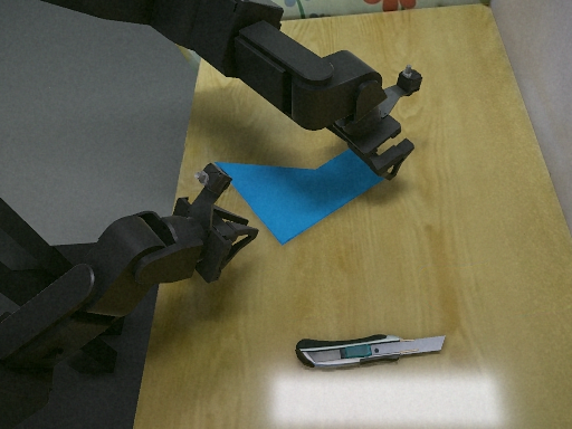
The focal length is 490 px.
What's the camera depth reading for the blue paper sheet seen at [257, 186]? No need to be exact. Answer in a sentence.
=> From the viewpoint of this photo, the blue paper sheet seen at [257, 186] is 0.78 m away.
Give me the range from the camera to the point at [143, 337]. No need to be exact. Answer in a sentence.
=> In camera coordinates, the point at [143, 337] has a depth of 1.20 m.
Quick one: depth of the point at [196, 188]? No need to be exact. Answer in a sentence.
=> In this image, the depth of the point at [196, 188] is roughly 0.80 m.
is the camera less than 0.3 m away from the point at [337, 358]
Yes or no?
=> no
How far is the blue paper sheet seen at [257, 186] to the point at [295, 222]? No need to be exact. Answer in a sentence.
=> The vector from the blue paper sheet seen at [257, 186] to the point at [295, 222] has a length of 0.10 m.
Which of the point at [295, 222] and the point at [106, 315] is at the front, depth-wise? Answer in a sentence.
=> Out of the point at [295, 222] and the point at [106, 315], closest to the camera is the point at [106, 315].
